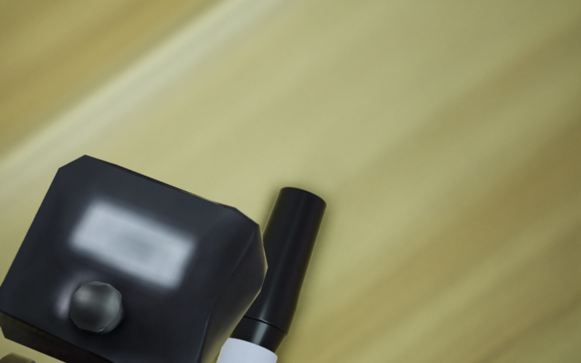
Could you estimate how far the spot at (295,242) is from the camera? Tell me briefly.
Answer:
I'd say 59.6 centimetres.
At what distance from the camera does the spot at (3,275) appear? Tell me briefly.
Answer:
Roughly 61.4 centimetres.
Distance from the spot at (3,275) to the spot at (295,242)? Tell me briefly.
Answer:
Roughly 8.0 centimetres.
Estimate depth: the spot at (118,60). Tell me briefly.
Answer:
Its depth is about 62.9 centimetres.
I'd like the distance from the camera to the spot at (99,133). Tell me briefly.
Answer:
The spot at (99,133) sits about 62.4 centimetres away.
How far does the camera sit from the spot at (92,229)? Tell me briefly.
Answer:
It's about 40.7 centimetres away.
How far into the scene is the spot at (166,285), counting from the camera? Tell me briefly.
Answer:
The spot at (166,285) sits about 40.3 centimetres away.
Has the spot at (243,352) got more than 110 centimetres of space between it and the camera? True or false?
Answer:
False
